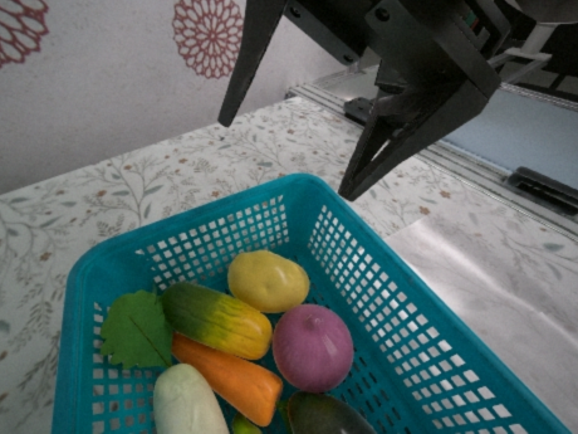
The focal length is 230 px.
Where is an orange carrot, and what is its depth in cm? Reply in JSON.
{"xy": [238, 375], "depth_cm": 20.5}
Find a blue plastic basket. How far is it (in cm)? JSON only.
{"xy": [102, 284], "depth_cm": 21.3}
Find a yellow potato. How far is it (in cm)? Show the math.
Position in the image: (280, 293)
Opposite edges: (231, 264), (304, 300)
Size in pixels = sqrt((304 - 231)^2 + (300 - 264)^2) = 81 px
Real size: about 9.1 cm
Depth = focal length * real size / size in pixels = 230 * 9.1 / 81 = 25.8 cm
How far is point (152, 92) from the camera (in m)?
0.517
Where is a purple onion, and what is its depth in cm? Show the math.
Position in the image: (309, 364)
Opposite edges: (272, 348), (353, 348)
Size in pixels = 353 - 272 = 81 px
Real size: about 7.2 cm
Depth = focal length * real size / size in pixels = 230 * 7.2 / 81 = 20.4 cm
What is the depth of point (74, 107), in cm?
45.4
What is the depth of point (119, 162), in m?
0.474
